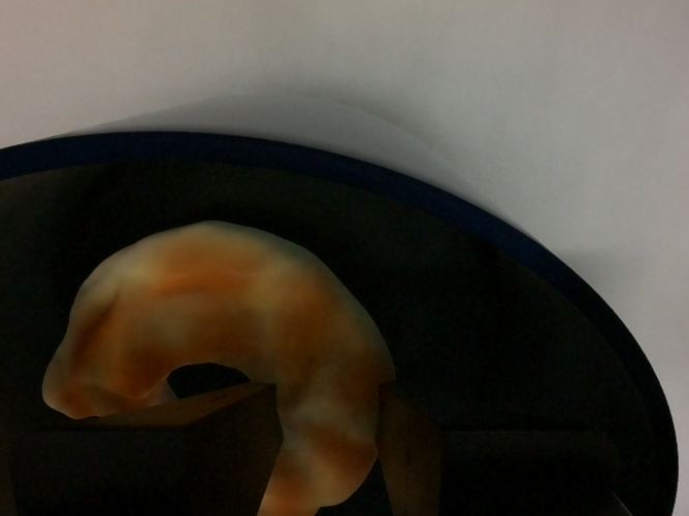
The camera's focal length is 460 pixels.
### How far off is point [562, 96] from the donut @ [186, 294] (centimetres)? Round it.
12

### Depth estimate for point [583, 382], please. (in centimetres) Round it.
10

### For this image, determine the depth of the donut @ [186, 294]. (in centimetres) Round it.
12

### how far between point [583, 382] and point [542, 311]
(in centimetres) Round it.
2

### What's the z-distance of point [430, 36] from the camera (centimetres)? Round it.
13

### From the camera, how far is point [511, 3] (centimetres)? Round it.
12

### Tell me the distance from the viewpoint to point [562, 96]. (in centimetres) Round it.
13

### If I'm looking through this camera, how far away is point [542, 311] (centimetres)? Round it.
12

